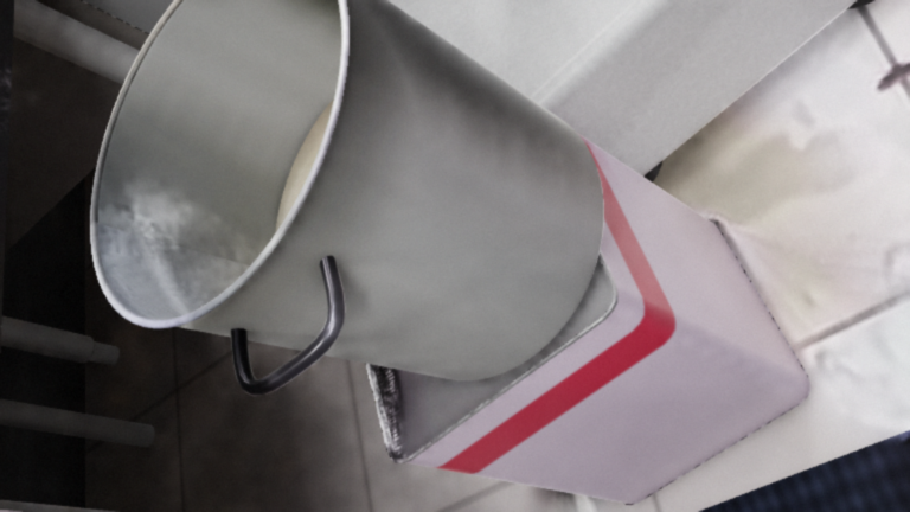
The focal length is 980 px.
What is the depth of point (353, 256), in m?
0.57
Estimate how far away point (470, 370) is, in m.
0.73
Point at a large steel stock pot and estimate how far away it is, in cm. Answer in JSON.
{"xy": [224, 138], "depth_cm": 76.0}
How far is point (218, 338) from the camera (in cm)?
163.3
